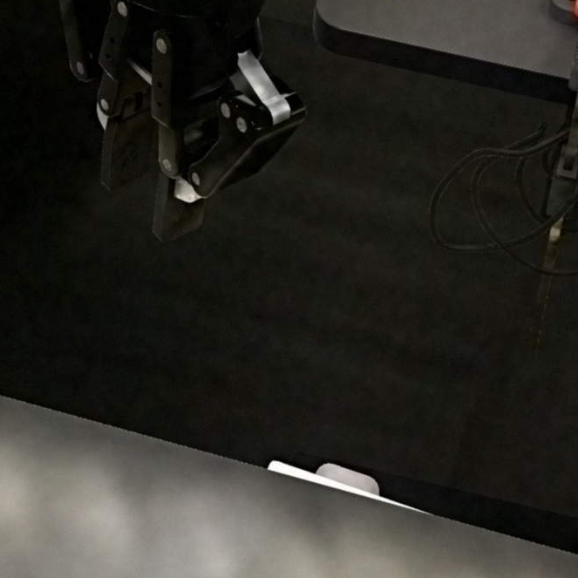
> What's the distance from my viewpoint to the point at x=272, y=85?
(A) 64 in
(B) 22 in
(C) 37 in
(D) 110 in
(C)
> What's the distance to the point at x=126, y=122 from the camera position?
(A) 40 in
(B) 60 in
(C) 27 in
(A)
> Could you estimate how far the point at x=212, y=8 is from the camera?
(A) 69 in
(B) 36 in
(B)
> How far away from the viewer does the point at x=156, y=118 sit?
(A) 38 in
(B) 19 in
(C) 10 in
(A)
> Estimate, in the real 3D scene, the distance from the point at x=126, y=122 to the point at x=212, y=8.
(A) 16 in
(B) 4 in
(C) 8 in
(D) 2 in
(B)
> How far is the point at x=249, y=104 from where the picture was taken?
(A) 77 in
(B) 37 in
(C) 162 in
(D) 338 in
(B)
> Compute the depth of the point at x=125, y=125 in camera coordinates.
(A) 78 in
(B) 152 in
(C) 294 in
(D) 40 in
(D)
